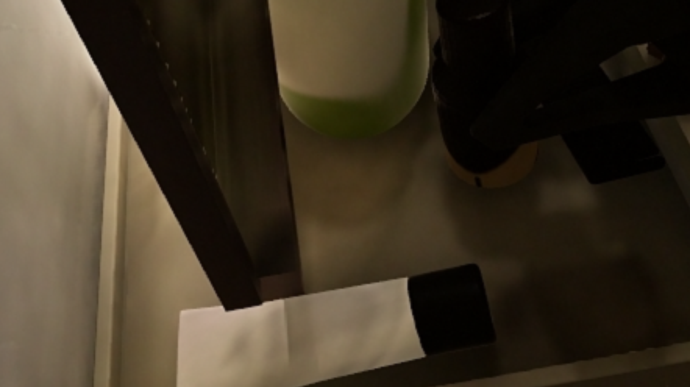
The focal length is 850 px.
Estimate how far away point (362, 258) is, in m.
0.291
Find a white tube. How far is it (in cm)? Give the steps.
Position in the image: (242, 370)
Endpoints: (176, 367), (410, 309)
Size in the image = sqrt((410 - 176)**2 + (367 - 309)**2) = 241 px
Actual size ~ 7.8 cm
Distance from the camera = focal length * actual size / size in the image = 850 * 7.8 / 241 = 27.5 cm
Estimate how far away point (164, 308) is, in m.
0.294
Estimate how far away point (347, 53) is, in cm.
28.5
